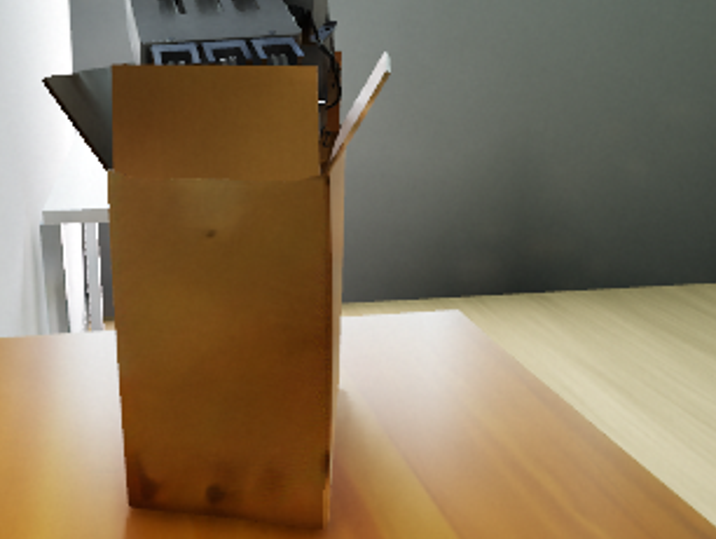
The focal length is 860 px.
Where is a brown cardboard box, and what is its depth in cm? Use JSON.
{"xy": [204, 444], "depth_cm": 52.2}
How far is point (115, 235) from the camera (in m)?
0.496
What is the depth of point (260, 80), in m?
0.466
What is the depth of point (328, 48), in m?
0.615
